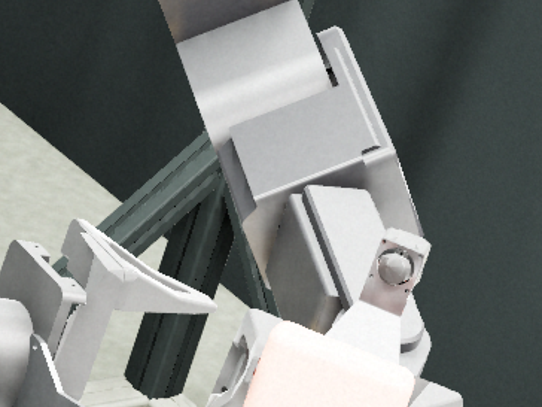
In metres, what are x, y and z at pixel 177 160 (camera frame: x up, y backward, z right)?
(0.044, -3.003, -0.095)

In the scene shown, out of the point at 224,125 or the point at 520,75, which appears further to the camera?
the point at 520,75

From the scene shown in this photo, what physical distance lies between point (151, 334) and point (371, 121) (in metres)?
1.320

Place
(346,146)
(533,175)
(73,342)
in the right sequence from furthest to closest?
1. (533,175)
2. (346,146)
3. (73,342)

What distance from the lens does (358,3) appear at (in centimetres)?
333.2

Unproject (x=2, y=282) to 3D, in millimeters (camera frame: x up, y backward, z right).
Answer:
(-38, -1430, -131)

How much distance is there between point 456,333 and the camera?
3254 millimetres

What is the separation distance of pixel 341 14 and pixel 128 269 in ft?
6.507

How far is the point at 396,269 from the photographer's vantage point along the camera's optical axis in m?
1.580

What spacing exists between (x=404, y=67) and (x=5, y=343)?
1955 mm

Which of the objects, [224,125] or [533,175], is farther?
[533,175]

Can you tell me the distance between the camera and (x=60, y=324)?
1383mm

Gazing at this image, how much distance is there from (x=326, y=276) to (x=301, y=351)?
0.248 metres

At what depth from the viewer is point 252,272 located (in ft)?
9.825

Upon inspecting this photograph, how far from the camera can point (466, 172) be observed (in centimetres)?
323.5

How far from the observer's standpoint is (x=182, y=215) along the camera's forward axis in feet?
9.854

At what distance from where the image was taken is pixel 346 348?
1.496 m

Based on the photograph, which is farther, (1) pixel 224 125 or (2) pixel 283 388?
(1) pixel 224 125

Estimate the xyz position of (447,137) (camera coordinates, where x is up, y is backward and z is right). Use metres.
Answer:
(0.073, -3.253, 0.196)

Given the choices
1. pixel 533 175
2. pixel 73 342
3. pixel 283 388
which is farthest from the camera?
pixel 533 175

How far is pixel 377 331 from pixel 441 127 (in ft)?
5.491

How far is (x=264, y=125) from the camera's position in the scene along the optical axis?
1.845 m
